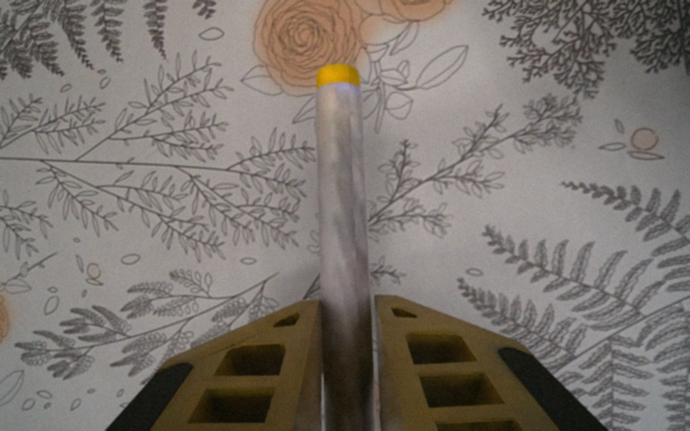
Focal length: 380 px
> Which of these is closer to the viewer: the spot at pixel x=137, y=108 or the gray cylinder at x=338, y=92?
the gray cylinder at x=338, y=92
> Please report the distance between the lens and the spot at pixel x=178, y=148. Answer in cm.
about 14.5 centimetres
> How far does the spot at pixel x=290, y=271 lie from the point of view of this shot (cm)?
about 14.0 centimetres
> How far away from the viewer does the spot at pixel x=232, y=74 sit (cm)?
about 14.1 centimetres
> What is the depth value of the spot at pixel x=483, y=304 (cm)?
about 13.1 centimetres
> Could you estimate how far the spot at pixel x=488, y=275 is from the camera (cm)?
about 13.0 centimetres
